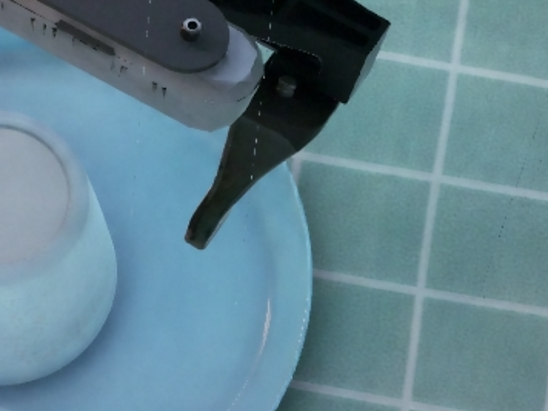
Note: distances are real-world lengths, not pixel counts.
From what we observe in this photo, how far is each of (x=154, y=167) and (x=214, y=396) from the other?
81mm

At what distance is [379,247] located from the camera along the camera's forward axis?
1.19 meters

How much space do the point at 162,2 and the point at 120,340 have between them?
253 mm

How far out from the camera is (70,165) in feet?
3.61

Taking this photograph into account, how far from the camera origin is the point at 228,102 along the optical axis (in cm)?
93.3

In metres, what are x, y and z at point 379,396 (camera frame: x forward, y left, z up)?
(1.174, -0.034, -0.062)

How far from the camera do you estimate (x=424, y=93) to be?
47.53 inches

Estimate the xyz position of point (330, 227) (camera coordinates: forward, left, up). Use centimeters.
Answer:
(119.1, -1.9, -0.7)

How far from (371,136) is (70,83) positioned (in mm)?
102

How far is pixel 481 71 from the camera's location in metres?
1.21

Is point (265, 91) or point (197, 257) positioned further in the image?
point (197, 257)

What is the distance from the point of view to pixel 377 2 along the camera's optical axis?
1216mm

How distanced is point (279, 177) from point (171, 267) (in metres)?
0.05

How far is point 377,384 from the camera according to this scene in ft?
3.85

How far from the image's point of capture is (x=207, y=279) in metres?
1.18

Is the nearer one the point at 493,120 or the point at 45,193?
the point at 45,193

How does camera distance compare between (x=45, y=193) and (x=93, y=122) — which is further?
(x=93, y=122)
